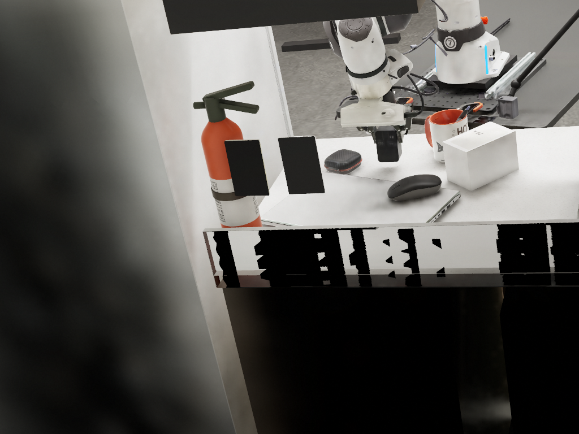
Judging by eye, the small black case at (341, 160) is 253 cm from the camera.
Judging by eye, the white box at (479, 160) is 234 cm from the camera.
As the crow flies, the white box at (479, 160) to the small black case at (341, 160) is 34 cm.
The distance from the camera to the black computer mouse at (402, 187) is 233 cm.
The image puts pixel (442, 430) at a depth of 228 cm.
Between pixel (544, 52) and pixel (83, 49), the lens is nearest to pixel (83, 49).
